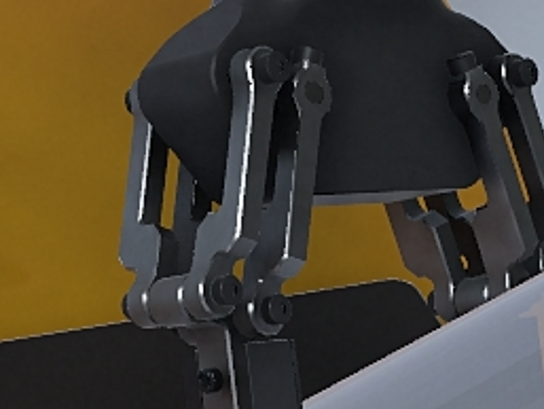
The surface at [460, 172] lies at roughly fifty-four centimetres from the camera.
Given the surface at [297, 304] and the surface at [460, 126], the farther one from the lens is the surface at [297, 304].
In camera coordinates, the surface at [132, 301] has a depth of fifty centimetres.
The real-world distance between the surface at [443, 51] and the surface at [310, 60] is approximately five centimetres.
From the lens, the surface at [310, 60] is about fifty-one centimetres away.
The segment joining the surface at [460, 126] and the surface at [187, 217] has a length of seven centimetres.
